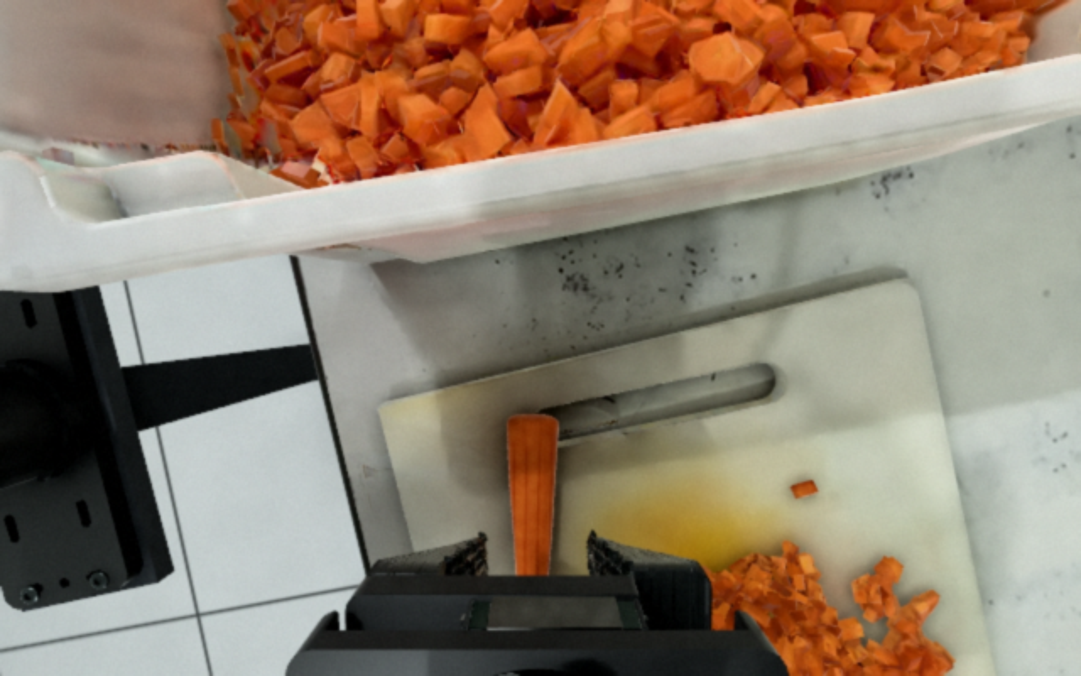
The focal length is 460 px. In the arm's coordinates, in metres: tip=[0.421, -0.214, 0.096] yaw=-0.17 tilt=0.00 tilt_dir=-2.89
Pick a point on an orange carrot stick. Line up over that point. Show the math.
Orange carrot stick: at (526, 453)
Where the gripper would land: (539, 504)
Offset right in the image ≈ -0.007 m
Offset up in the image ≈ 0.028 m
Image right, in the arm's axes = (cos(yaw), sin(yaw)) = (cos(-0.17), sin(-0.17)) = (0.986, -0.169)
Image up, in the arm's axes = (-sin(yaw), cos(yaw)) = (0.169, 0.986)
Move = offset right × image right + offset up × image up = -0.007 × (0.986, -0.169) + 0.028 × (0.169, 0.986) = (-0.002, 0.029) m
Target = tip + move = (0.421, -0.214) + (-0.002, 0.029) = (0.419, -0.185) m
Length of the move = √((-0.002)² + 0.029²) = 0.029 m
Lined up already (within 0.02 m)? 0.029 ≥ 0.02, so no
